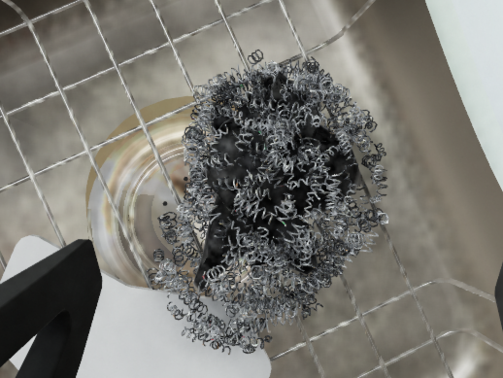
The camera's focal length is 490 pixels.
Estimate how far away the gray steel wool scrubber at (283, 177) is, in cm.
17.6
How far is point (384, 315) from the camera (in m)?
0.259
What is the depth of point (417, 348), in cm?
20.5
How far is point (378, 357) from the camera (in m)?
0.202
